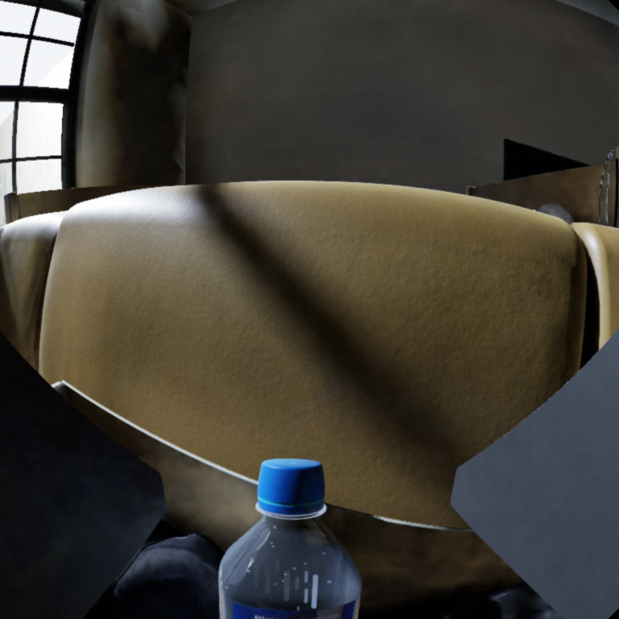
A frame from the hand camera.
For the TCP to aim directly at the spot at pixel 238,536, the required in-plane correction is four centimetres to the left and ten centimetres down.
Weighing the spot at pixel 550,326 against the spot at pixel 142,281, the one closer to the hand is the spot at pixel 550,326.
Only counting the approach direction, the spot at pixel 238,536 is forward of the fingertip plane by ten centimetres.
